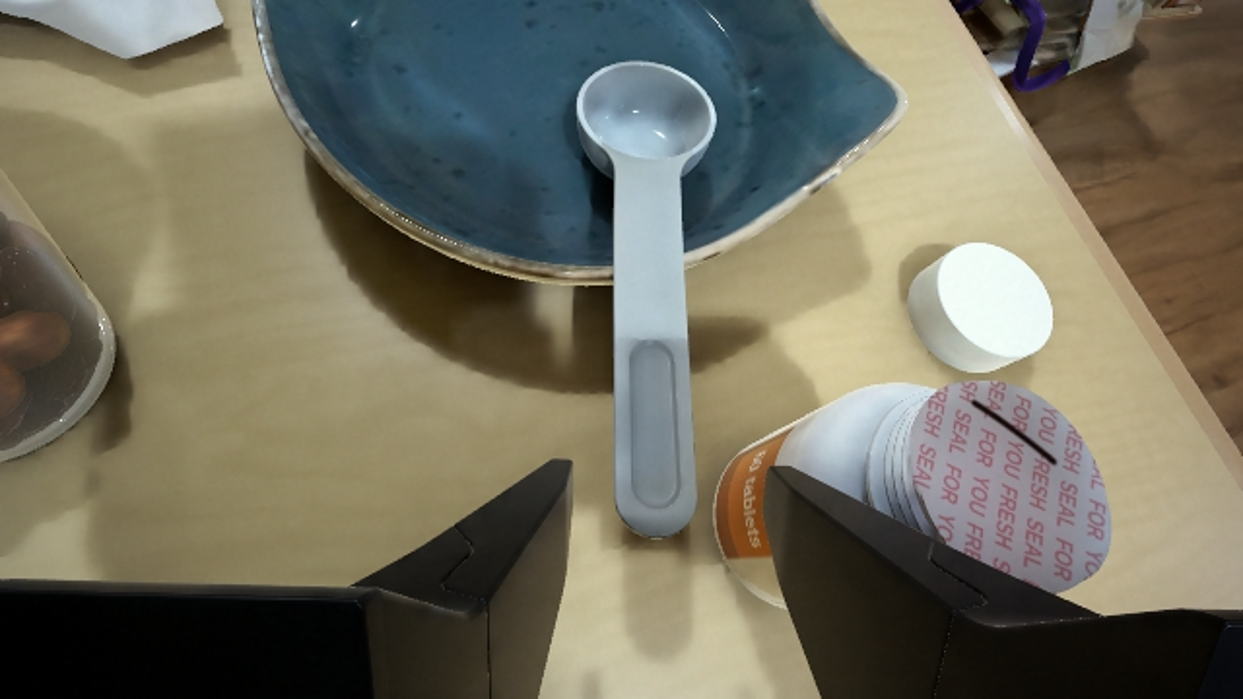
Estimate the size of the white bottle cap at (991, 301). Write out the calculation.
Actual size ≈ 4.6 cm
Edges: (926, 345), (1034, 273)
Apparent size = √((1034 − 926)² + (345 − 273)²) = 130 px
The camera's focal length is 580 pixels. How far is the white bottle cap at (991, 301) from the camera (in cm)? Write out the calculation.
Depth = focal length × actual size ÷ apparent size = 580 × 4.6 ÷ 130 = 20.5 cm
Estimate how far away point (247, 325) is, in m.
0.171
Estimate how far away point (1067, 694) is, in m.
0.044
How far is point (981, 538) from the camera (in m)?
0.093
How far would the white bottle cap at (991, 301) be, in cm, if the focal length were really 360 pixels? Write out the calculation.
Depth = focal length × actual size ÷ apparent size = 360 × 4.6 ÷ 130 = 12.7 cm
